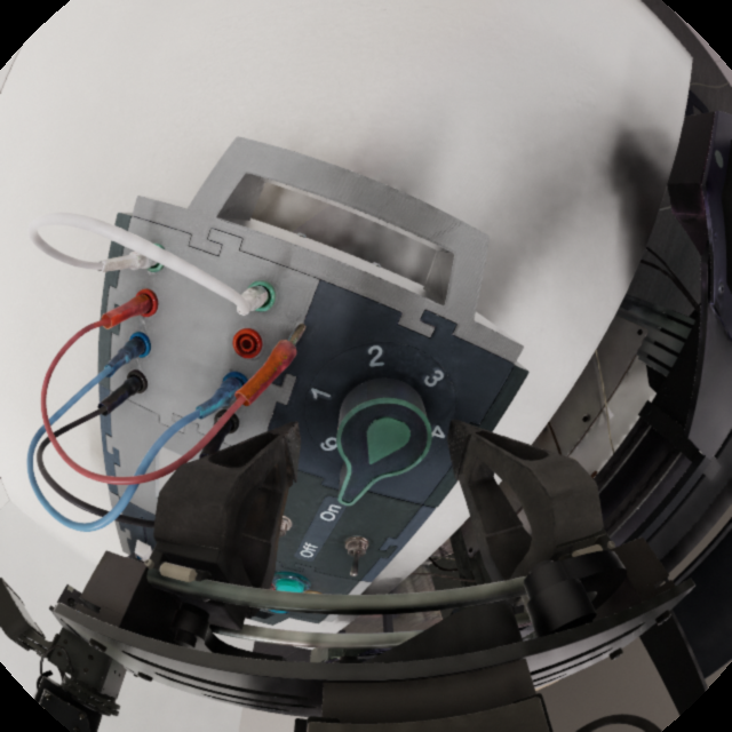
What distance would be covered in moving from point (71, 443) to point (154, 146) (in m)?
0.341

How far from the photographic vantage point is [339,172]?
11.3 centimetres

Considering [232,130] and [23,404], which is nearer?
[232,130]

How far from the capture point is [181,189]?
183 mm

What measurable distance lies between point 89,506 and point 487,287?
250 mm

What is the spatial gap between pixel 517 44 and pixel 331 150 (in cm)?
17.9

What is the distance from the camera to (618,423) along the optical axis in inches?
13.84

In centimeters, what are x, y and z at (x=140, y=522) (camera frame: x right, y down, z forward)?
(-7.4, 5.1, 7.9)

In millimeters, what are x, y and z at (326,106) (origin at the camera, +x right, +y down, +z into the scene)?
(-26, -173, 167)

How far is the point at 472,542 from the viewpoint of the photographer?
0.462m

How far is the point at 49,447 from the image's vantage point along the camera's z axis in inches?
10.80

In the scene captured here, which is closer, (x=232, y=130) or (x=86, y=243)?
(x=232, y=130)

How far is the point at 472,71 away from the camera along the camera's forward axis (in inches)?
6.06

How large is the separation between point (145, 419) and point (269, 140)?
0.635 feet

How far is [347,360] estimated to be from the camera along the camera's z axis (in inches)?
5.71

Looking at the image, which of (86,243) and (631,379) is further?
(631,379)

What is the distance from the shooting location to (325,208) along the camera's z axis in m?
0.195
